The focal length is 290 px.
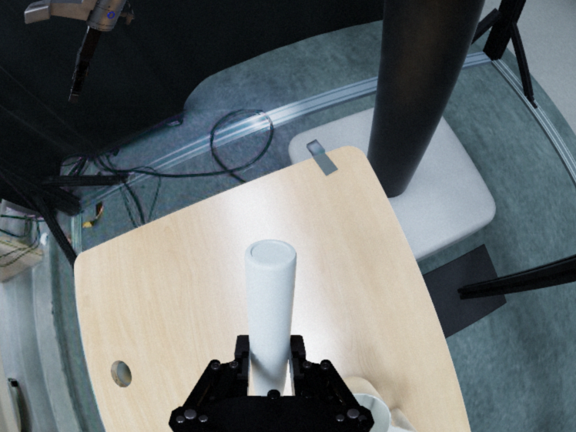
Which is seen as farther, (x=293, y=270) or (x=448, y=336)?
(x=448, y=336)

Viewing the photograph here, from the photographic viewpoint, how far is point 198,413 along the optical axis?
102 millimetres

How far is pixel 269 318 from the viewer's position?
0.441 ft

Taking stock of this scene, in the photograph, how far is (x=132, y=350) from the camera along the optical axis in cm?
39.4

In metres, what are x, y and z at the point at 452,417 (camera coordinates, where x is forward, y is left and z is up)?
(0.293, -0.237, -0.286)

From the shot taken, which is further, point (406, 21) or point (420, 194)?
point (420, 194)

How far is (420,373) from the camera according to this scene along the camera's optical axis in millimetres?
325

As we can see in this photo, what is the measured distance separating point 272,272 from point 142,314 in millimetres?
396

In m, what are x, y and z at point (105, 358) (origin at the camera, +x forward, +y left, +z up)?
(0.395, 0.318, -0.255)

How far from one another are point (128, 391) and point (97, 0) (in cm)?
65.6

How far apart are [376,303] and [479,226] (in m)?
0.521

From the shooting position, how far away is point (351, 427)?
0.327 feet

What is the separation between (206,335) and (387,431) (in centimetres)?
27.9

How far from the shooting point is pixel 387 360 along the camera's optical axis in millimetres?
340

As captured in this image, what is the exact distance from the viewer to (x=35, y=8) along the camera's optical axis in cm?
23.8

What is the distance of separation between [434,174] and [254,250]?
756mm

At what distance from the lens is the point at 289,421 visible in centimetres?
10.3

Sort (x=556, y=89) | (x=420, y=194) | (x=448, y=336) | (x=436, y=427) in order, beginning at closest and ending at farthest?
(x=436, y=427)
(x=420, y=194)
(x=448, y=336)
(x=556, y=89)

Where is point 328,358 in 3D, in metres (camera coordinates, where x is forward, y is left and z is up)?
(0.354, -0.056, -0.192)

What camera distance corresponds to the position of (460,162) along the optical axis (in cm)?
73.7

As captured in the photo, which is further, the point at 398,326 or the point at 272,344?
the point at 398,326

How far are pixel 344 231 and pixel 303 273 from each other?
8.3cm

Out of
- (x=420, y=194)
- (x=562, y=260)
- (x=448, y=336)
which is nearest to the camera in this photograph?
(x=562, y=260)
